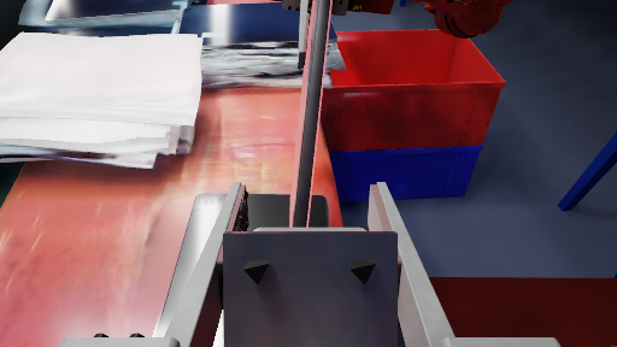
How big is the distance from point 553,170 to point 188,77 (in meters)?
1.679

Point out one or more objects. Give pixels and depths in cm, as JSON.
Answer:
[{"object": "bagged tablet", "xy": [242, 59], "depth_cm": 77.0}, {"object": "white sheet", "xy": [115, 134], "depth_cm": 55.9}, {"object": "dark tablet", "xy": [297, 195], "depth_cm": 23.9}]

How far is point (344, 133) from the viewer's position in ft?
4.710

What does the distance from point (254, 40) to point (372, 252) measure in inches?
29.74

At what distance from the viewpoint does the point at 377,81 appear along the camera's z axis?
5.795ft

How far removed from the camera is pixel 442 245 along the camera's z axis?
1502 millimetres

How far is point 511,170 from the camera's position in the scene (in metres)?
1.805

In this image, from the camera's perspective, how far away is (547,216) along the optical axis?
1611mm

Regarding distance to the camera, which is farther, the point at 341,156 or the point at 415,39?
the point at 415,39

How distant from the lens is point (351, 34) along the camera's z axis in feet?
5.335

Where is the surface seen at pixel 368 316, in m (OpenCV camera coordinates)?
(0.009, 0.022, 0.068)

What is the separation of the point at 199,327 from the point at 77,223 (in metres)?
0.520

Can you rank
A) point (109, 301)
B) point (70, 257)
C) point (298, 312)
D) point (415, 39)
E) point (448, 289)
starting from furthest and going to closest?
point (415, 39) → point (448, 289) → point (70, 257) → point (109, 301) → point (298, 312)

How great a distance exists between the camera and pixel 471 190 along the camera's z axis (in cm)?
170.9

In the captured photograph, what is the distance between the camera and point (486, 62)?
1.456 m

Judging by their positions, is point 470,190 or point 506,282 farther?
point 470,190

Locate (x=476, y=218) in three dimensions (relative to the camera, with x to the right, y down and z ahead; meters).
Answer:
(0.616, 0.166, 1.598)

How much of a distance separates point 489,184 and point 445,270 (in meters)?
0.498
